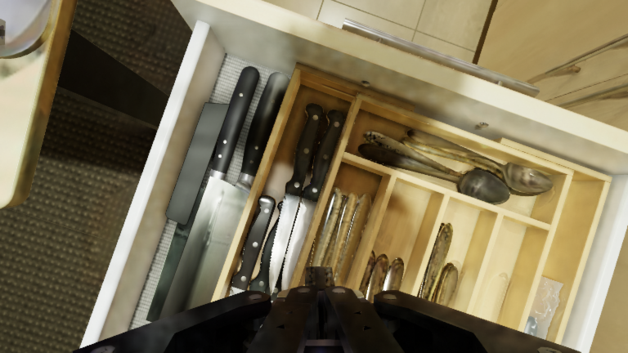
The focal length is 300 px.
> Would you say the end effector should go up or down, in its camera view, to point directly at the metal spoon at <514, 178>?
up
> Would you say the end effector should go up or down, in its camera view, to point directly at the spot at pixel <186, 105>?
up
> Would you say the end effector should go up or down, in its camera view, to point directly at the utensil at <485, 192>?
up
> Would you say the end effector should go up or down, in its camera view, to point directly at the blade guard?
up
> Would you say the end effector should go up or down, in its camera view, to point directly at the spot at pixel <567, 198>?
up
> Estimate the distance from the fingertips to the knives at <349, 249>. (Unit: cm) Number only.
17.4
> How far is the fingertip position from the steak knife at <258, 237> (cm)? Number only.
18.2
